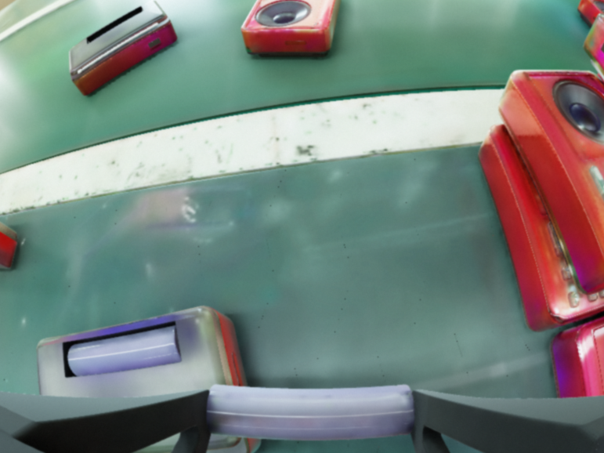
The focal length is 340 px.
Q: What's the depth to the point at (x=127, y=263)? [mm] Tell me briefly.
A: The point at (x=127, y=263) sits 191 millimetres from the camera.
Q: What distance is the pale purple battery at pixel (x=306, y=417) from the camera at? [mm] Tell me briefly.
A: The pale purple battery at pixel (x=306, y=417) appears at a camera distance of 94 millimetres.
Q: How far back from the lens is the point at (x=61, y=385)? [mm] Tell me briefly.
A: The estimated depth of the point at (x=61, y=385) from the camera is 129 millimetres.
